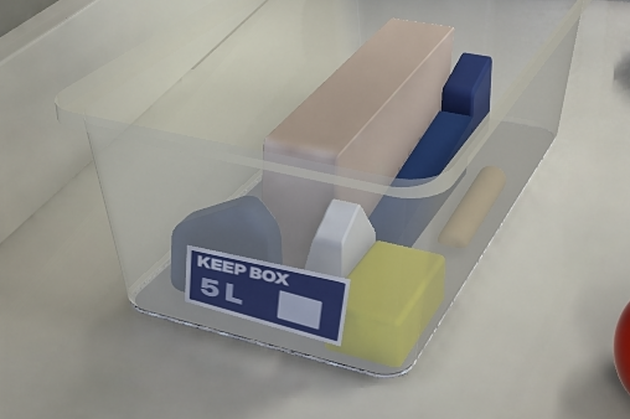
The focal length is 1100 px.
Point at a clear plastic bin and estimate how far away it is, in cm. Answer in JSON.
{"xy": [331, 258], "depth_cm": 50.1}
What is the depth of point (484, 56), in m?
0.735
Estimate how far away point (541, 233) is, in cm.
64.4
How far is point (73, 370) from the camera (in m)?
0.528
